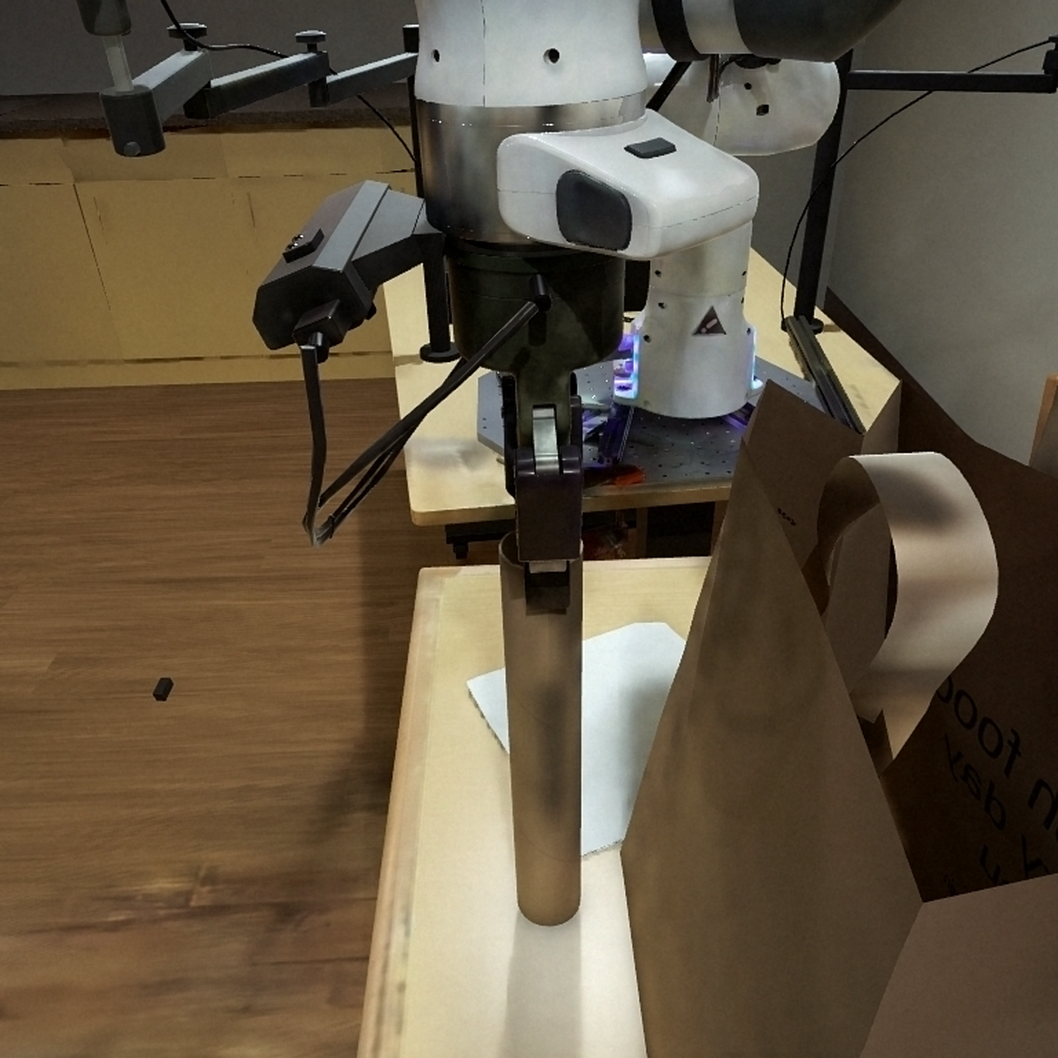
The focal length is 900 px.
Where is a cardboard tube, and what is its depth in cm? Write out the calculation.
Location: (548, 677)
Edge pixels: (508, 728), (581, 728)
Apparent size = 581 − 508 = 73 px
True size ≈ 4.1 cm
Distance from the camera = focal length × true size ÷ apparent size = 900 × 4.1 ÷ 73 = 50.5 cm
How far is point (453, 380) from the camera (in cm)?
32.6
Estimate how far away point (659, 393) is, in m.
1.065
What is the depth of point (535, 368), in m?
0.365
